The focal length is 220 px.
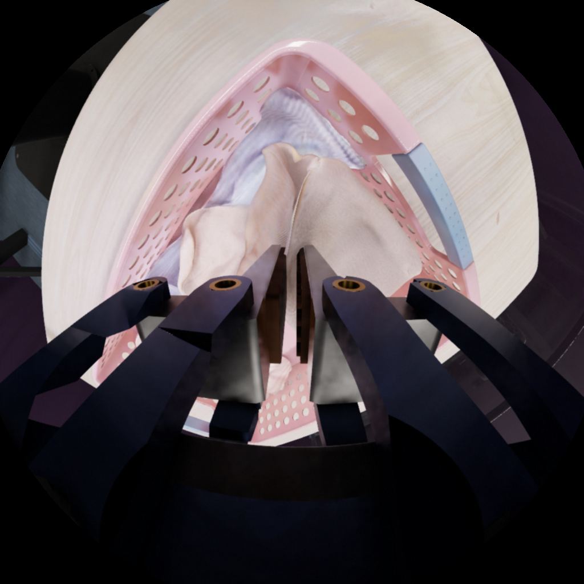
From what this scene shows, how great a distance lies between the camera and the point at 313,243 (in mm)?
98

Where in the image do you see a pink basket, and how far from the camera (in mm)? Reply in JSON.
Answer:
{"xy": [321, 61], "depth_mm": 44}

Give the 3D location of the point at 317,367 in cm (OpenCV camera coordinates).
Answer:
(0.5, 1.5, 4.0)

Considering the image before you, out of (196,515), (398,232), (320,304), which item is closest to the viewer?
(196,515)

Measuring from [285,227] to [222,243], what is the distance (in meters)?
0.053

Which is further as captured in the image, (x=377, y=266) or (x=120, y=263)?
(x=377, y=266)

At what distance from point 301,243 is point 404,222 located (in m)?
0.093

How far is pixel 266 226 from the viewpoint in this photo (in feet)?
0.361

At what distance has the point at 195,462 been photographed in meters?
0.013

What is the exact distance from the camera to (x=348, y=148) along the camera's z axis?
10.0cm

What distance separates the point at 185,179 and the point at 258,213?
0.141ft

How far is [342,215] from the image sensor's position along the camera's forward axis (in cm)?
9.8

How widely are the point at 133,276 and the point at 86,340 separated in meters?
0.113

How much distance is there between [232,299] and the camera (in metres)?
0.032

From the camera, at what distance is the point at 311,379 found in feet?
0.138

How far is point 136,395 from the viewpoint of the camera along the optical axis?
1.4 cm

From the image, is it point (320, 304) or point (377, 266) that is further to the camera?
point (377, 266)

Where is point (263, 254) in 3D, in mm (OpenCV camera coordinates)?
(-11, -14, 79)
